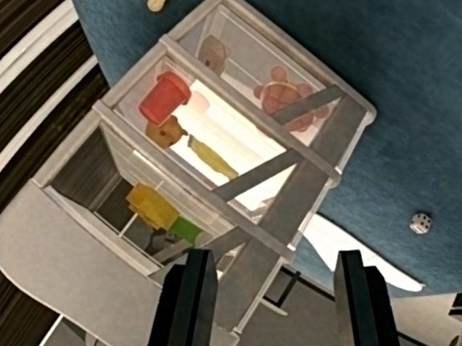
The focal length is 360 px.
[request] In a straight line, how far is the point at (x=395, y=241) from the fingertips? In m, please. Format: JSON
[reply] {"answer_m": 0.378}
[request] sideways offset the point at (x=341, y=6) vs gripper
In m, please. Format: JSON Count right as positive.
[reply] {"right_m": 0.039}
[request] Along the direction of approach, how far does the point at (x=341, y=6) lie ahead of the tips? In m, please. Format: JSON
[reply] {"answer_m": 0.152}
